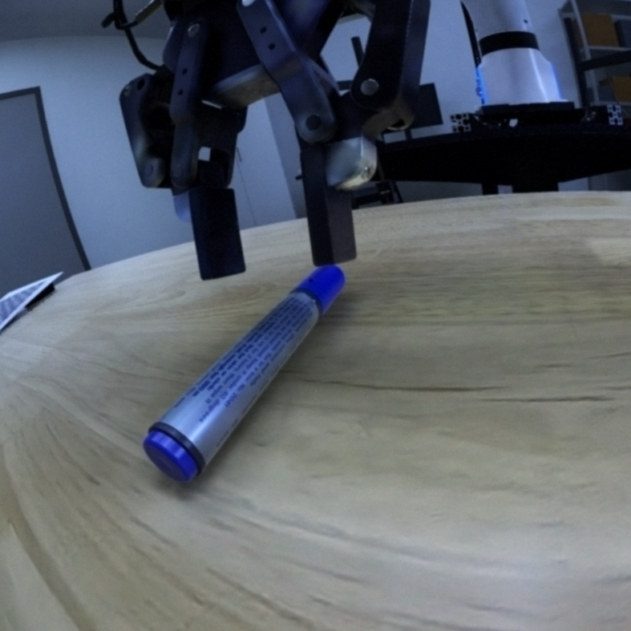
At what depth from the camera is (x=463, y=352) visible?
0.358ft

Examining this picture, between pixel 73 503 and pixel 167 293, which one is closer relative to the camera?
pixel 73 503

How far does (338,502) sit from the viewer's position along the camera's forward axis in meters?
0.07

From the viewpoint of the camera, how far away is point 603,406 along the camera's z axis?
0.221ft

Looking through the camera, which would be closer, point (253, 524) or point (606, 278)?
point (253, 524)

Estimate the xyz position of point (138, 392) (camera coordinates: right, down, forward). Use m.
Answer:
(-0.081, 0.035, 0.142)

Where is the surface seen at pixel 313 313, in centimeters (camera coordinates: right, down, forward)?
(-0.1, -0.1, 14.3)

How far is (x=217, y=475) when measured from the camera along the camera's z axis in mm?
88

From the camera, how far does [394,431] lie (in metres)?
0.09

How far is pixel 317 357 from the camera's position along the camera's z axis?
0.433 ft

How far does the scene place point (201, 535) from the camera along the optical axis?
0.07 metres

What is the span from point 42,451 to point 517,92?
69.5 cm

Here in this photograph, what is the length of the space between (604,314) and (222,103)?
0.17 meters

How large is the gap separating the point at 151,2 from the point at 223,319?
0.20m

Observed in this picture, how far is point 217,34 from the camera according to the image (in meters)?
0.10

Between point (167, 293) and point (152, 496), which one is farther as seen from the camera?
point (167, 293)

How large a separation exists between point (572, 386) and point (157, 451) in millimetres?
115
